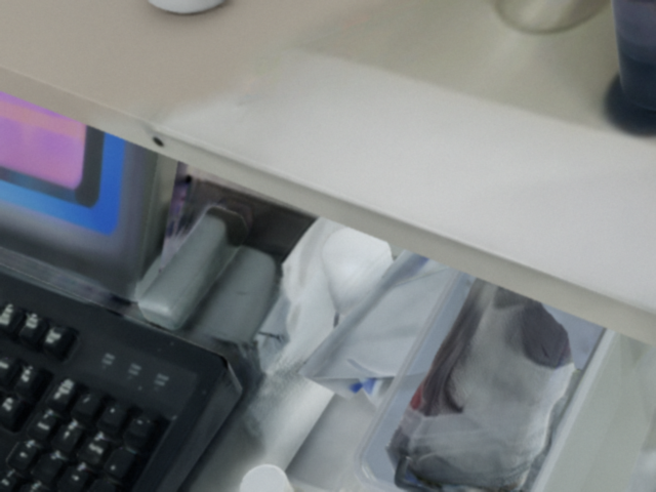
In camera coordinates, the point at (x=525, y=359) has a depth of 32.6 inches.
The distance of the point at (x=489, y=439) from the point at (x=483, y=479) is about 0.9 inches.
In this image, the depth of the point at (x=489, y=439) is roughly 31.9 inches.
Of the point at (x=250, y=248) and the point at (x=425, y=439), the one in front from the camera's view is the point at (x=425, y=439).
From where the picture was taken, the point at (x=494, y=394) is about 32.1 inches away.
The point at (x=483, y=479) is at a depth of 31.7 inches.
The depth of the point at (x=181, y=258) is 34.6 inches.
